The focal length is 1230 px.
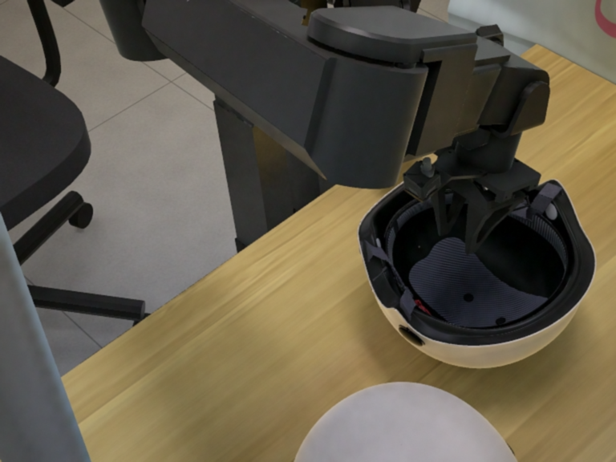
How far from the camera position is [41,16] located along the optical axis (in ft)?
7.08

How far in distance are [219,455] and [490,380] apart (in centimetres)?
29.9

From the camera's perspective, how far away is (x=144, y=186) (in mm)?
2678

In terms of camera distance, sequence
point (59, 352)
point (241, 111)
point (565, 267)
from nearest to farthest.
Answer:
point (241, 111) → point (565, 267) → point (59, 352)

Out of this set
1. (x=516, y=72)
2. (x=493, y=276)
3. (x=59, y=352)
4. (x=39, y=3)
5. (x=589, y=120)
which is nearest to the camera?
(x=516, y=72)

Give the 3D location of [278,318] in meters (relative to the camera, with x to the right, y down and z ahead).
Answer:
(-0.033, 0.100, 1.402)

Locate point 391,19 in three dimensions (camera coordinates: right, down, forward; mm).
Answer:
(62, -156, 910)

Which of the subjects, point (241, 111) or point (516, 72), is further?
point (516, 72)

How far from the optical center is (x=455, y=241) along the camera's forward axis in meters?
1.39

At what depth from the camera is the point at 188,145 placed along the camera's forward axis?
108.75 inches

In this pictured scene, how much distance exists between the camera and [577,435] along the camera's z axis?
1258mm

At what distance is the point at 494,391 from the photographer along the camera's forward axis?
1306 millimetres

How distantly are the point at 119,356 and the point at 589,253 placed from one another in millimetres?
528

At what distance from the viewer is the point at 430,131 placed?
0.93m

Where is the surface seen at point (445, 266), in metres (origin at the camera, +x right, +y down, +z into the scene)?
(0.154, 0.040, 1.379)

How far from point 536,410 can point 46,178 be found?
1.02m

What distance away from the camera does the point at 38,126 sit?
2093mm

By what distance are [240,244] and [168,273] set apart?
820mm

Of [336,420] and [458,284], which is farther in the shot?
[458,284]

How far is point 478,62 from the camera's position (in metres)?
1.02

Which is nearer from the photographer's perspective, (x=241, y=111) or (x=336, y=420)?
(x=241, y=111)

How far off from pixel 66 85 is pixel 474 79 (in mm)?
2082

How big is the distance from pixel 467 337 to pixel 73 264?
146.2 cm
